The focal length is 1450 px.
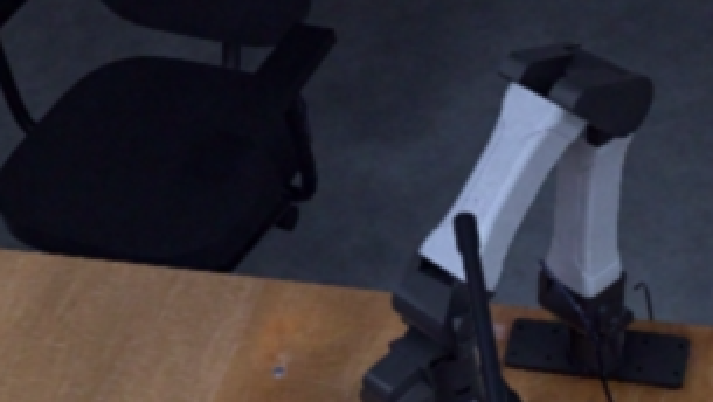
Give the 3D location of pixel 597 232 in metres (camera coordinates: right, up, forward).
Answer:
(0.241, -0.032, 1.454)

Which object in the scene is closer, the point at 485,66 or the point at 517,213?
the point at 517,213

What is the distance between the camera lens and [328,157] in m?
3.08

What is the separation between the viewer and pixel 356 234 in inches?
114.02

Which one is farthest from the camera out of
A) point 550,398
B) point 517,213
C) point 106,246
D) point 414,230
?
point 414,230

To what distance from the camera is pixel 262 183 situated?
2.32 metres

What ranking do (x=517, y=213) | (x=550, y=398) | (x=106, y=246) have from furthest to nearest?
(x=106, y=246) → (x=550, y=398) → (x=517, y=213)

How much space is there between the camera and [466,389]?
1.41 m

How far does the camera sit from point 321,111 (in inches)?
125.83

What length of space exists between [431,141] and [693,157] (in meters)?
0.54

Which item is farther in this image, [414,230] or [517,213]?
[414,230]

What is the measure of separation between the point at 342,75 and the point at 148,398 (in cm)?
168.6

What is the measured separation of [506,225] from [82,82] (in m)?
1.43

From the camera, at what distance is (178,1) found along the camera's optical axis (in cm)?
246.5

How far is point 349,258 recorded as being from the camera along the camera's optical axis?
9.355ft

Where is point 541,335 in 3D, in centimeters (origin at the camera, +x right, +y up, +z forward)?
(21.0, -15.3, 164.7)

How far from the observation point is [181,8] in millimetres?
2471

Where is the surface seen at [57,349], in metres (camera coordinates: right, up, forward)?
(-0.367, -0.182, 1.763)

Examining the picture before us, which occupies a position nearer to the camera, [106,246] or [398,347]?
[398,347]

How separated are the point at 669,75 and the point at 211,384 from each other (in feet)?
5.63

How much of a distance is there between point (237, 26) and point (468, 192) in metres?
1.18

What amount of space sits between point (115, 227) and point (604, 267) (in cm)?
103.3

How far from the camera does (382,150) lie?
306.9 cm
